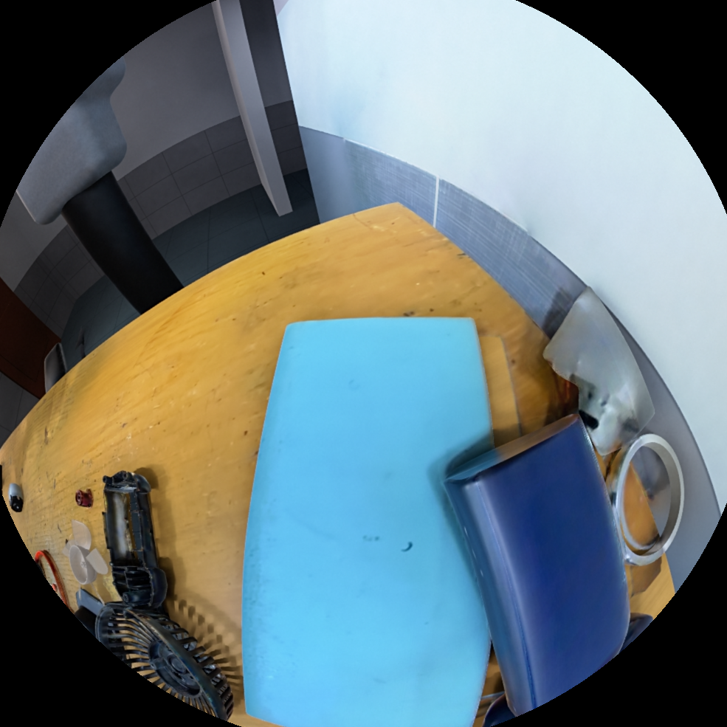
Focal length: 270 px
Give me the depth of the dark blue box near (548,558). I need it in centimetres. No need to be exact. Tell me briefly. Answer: Looks like 4 cm.
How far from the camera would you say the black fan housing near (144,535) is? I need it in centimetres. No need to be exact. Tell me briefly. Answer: Approximately 7 cm.
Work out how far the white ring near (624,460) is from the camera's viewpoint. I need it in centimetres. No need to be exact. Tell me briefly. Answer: About 7 cm.
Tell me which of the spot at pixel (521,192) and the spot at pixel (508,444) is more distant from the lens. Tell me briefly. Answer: The spot at pixel (521,192) is more distant.
